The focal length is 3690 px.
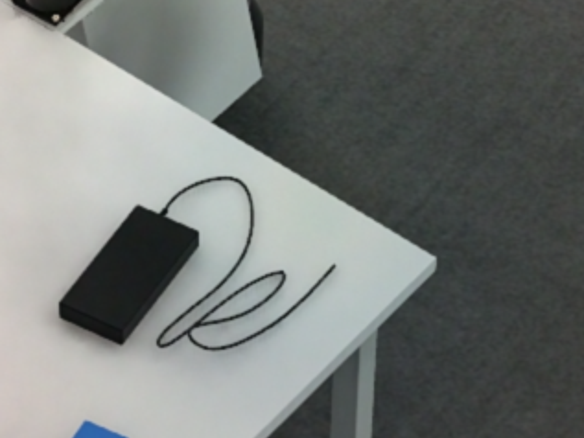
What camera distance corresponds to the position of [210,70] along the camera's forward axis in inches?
212.08

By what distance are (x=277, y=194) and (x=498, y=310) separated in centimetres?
93.5

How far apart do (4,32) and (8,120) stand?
0.515ft

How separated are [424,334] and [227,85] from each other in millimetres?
468

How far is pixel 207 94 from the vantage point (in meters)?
5.402

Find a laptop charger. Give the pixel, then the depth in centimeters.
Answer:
[126,289], 446.1 centimeters

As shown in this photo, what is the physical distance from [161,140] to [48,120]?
14.7 cm

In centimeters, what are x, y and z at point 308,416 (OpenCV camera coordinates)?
(2.4, 28.6, 533.0)

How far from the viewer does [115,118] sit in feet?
15.384

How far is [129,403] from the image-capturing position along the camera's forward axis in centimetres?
438.4

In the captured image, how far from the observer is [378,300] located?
449.6 centimetres

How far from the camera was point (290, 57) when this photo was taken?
19.045 ft

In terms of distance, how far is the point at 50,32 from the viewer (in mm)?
4788

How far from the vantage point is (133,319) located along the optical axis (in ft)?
14.562

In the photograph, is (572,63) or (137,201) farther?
(572,63)

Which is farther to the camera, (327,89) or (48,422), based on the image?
(327,89)

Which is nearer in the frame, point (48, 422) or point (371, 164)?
point (48, 422)

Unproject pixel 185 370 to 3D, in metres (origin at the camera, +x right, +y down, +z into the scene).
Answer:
(-0.128, 0.182, 4.419)
